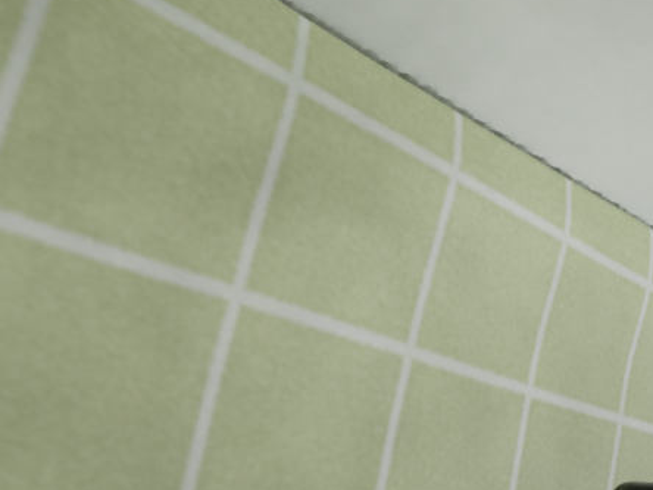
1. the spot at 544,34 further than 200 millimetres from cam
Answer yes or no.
no
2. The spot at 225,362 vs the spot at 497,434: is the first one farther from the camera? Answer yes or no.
no
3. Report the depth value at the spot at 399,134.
170 millimetres
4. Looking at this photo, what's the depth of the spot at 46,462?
122 millimetres
